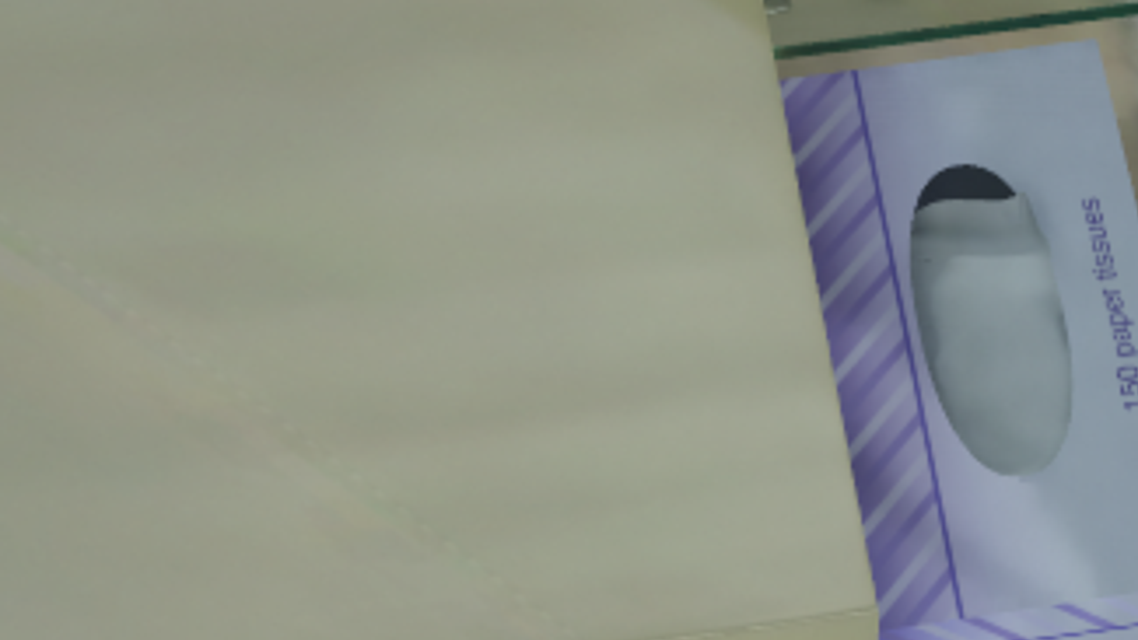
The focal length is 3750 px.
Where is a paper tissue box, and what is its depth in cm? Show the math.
Pixel: (985, 347)
Opposite edges: (924, 349), (1063, 322)
Apparent span = sqrt((1063 - 924)^2 + (349 - 322)^2) = 142 px
Actual span: about 4.5 cm
Distance from the camera = focal length * actual span / apparent span = 3750 * 4.5 / 142 = 118.8 cm
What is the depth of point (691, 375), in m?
1.12
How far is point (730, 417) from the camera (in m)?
1.11
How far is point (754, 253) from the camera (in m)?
1.15
